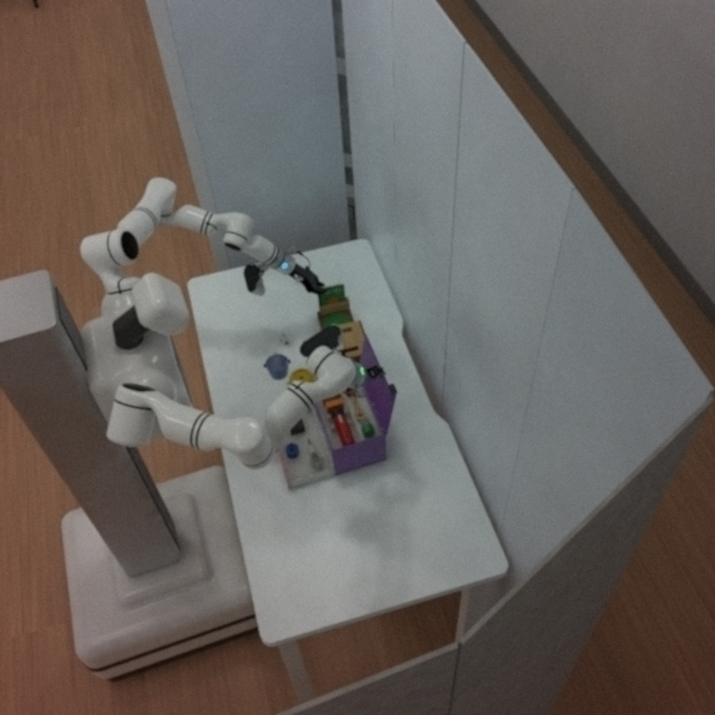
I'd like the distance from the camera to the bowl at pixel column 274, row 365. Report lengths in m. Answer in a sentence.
The photo places the bowl at pixel column 274, row 365 at a depth of 2.24 m.

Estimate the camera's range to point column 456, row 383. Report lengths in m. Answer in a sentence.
Point column 456, row 383 appears at a camera distance of 1.95 m.

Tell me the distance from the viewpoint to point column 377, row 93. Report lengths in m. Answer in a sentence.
The distance between the lens and point column 377, row 93 is 1.97 m.

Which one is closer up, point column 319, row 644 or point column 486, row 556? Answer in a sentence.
In the depth comparison of point column 319, row 644 and point column 486, row 556, the closer one is point column 486, row 556.

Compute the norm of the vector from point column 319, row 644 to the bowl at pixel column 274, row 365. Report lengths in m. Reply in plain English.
Straight-line distance, point column 319, row 644 to the bowl at pixel column 274, row 365: 0.93 m.

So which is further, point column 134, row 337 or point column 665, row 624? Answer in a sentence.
From the camera's viewpoint, the farther of point column 134, row 337 and point column 665, row 624 is point column 665, row 624.

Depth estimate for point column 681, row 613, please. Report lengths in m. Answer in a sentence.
The scene depth at point column 681, row 613 is 2.50 m.

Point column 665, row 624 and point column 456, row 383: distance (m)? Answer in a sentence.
The actual distance between point column 665, row 624 and point column 456, row 383 is close to 1.19 m.

